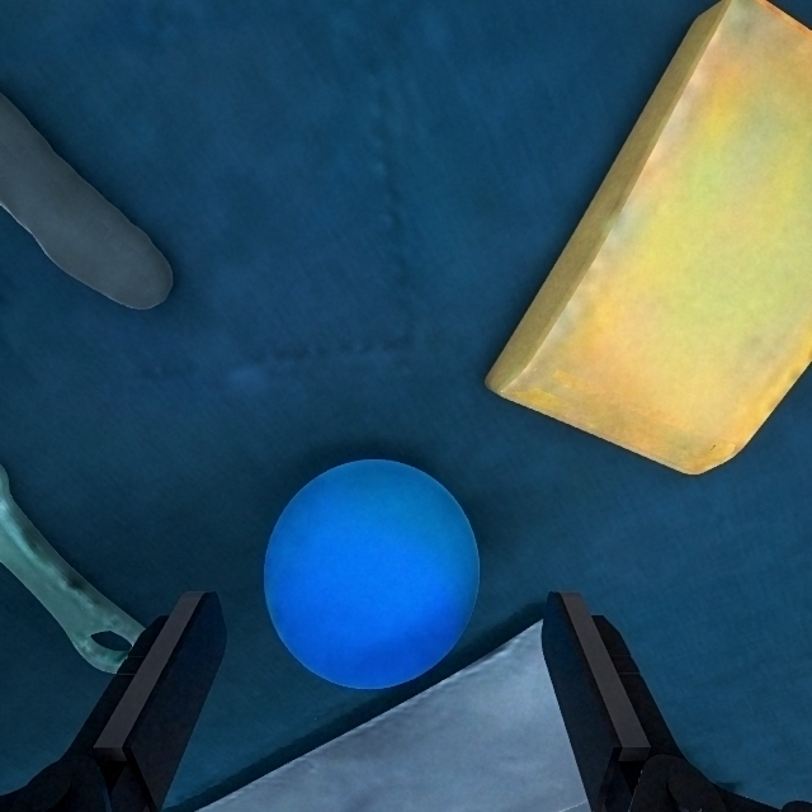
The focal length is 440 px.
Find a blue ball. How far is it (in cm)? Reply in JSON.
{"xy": [374, 610], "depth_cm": 10.2}
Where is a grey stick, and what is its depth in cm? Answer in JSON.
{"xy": [146, 273], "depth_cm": 11.3}
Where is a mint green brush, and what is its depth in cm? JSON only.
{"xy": [66, 603], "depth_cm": 17.3}
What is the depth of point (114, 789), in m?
0.075
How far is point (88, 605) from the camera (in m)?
0.174
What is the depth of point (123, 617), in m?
0.181
